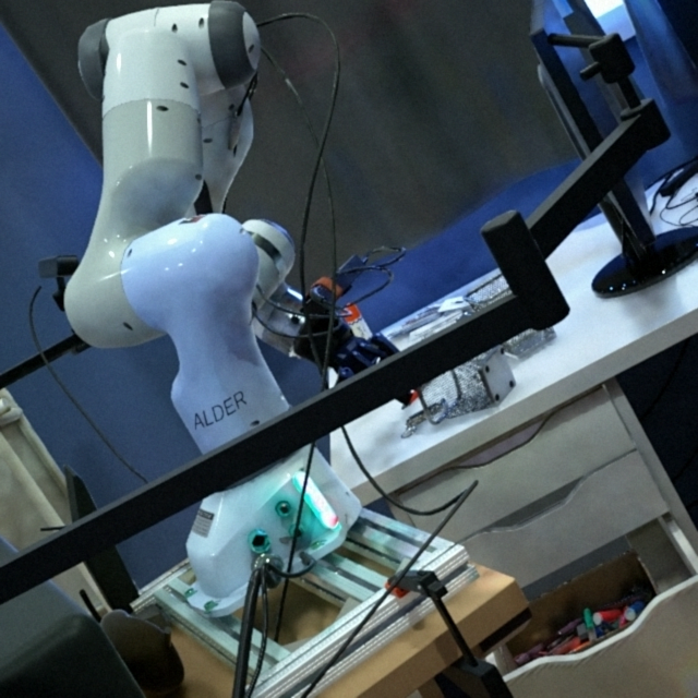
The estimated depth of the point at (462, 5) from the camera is 2.7 m.
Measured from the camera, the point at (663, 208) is 2.7 m away.
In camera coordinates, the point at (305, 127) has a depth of 2.8 m.
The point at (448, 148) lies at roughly 2.8 m from the camera.
